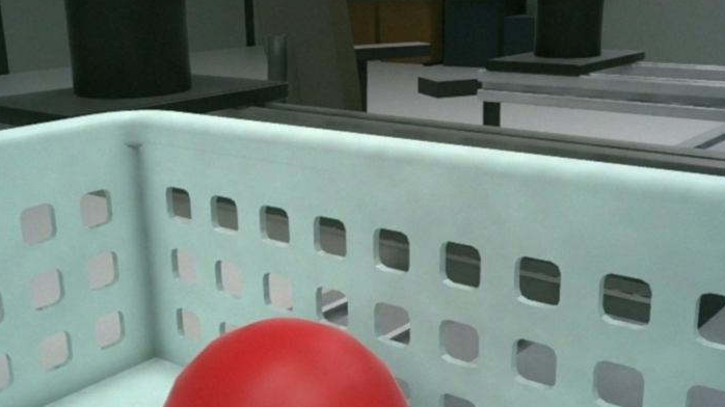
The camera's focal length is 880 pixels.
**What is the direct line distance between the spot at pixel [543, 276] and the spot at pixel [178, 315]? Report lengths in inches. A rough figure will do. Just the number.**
5

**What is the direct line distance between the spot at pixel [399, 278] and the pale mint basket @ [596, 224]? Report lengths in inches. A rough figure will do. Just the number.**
2

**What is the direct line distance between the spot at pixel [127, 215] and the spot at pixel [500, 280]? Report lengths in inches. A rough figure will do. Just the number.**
4

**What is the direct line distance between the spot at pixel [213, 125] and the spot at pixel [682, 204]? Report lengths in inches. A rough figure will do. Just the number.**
4

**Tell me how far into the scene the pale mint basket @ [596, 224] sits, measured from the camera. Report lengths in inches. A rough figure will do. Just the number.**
6

